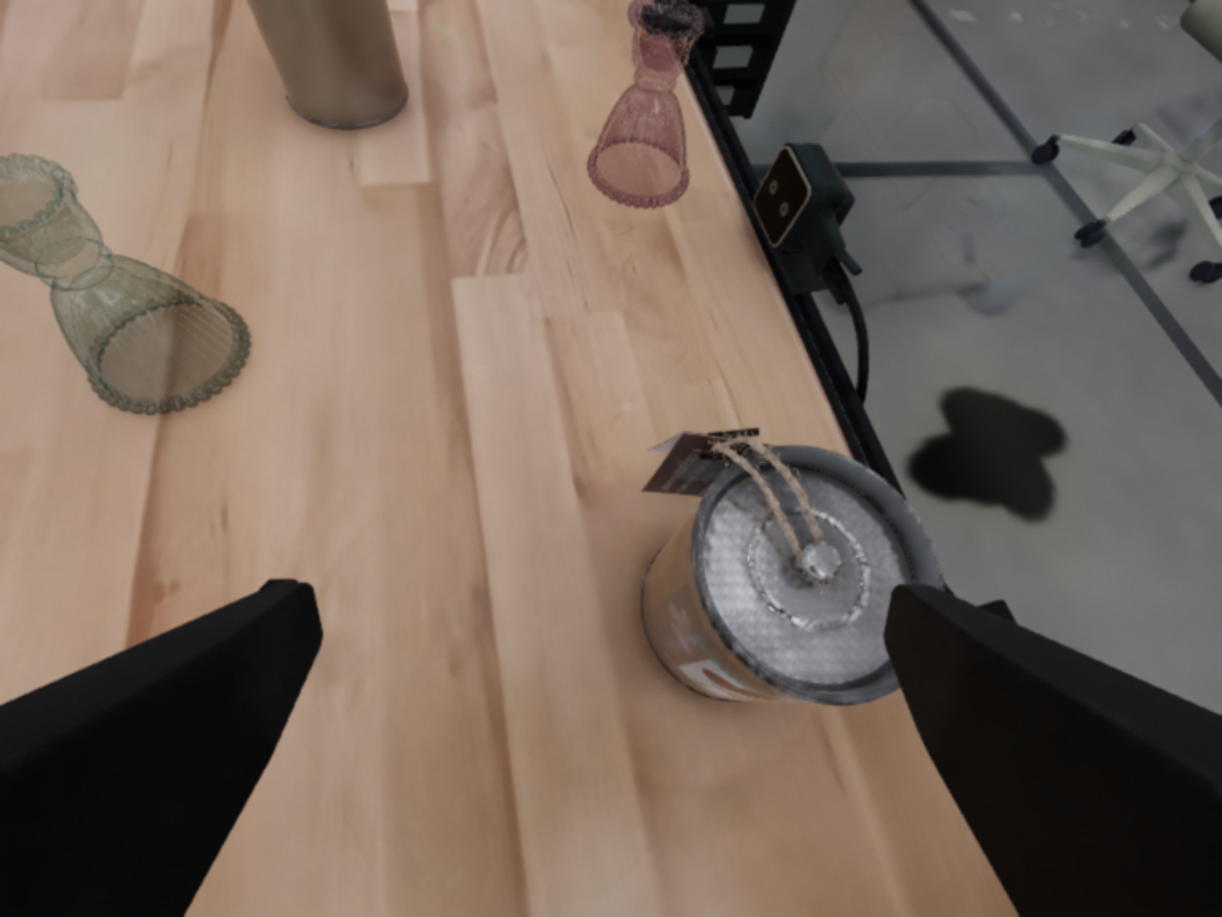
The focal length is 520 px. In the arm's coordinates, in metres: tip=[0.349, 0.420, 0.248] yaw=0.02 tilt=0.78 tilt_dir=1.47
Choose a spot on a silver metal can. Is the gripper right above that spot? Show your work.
Silver metal can: at (681, 640)
Going straight down, the gripper lands at: (565, 666)
Gap right in the image ~ 0.038 m
Gap up in the image ~ 0.006 m
Image right, in the arm's axes = (cos(yaw), sin(yaw)) = (cos(0.02), sin(0.02)) = (1.000, 0.020)
Image up, in the arm's axes = (-sin(yaw), cos(yaw)) = (-0.020, 1.000)
Move = gap right * image right + gap up * image up = 0.038 * (1.000, 0.020) + 0.006 * (-0.020, 1.000) = (0.038, 0.007) m
Target = tip + move = (0.349, 0.420) + (0.038, 0.007) = (0.387, 0.427) m
Length of the move = sqrt(0.038**2 + 0.007**2) = 0.039 m
Lined up (within 0.02 m)? 0.039 >= 0.02, so no
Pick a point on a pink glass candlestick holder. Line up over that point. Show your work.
Pink glass candlestick holder: at (630, 159)
Going straight down, the gripper lands at: (565, 666)
Gap right in the image ~ 0.029 m
Gap up in the image ~ 0.283 m
Image right, in the arm's axes = (cos(yaw), sin(yaw)) = (cos(0.02), sin(0.02)) = (1.000, 0.020)
Image up, in the arm's axes = (-sin(yaw), cos(yaw)) = (-0.020, 1.000)
Move = gap right * image right + gap up * image up = 0.029 * (1.000, 0.020) + 0.283 * (-0.020, 1.000) = (0.023, 0.284) m
Target = tip + move = (0.349, 0.420) + (0.023, 0.284) = (0.372, 0.704) m
Length of the move = sqrt(0.023**2 + 0.284**2) = 0.285 m
Already lined up (within 0.02 m)? 0.285 >= 0.02, so no
